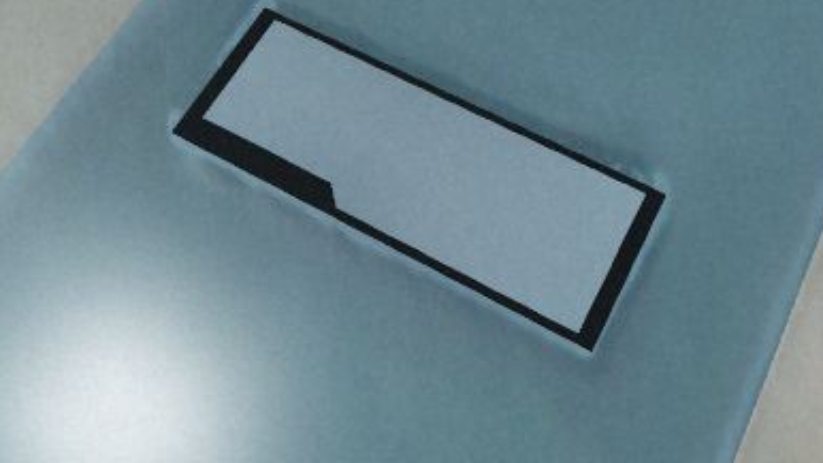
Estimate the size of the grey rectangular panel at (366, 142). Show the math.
Real size: about 25.8 cm
Edges: (218, 68), (628, 273)
Size in the image = sqrt((628 - 218)^2 + (273 - 68)^2) = 458 px
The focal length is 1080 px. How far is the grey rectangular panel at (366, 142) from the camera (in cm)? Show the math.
Depth = focal length * real size / size in the image = 1080 * 25.8 / 458 = 60.8 cm
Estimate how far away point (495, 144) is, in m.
0.607
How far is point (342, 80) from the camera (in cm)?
63.2
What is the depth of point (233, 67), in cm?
64.1
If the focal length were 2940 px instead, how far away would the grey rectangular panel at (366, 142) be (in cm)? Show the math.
Depth = focal length * real size / size in the image = 2940 * 25.8 / 458 = 165.6 cm
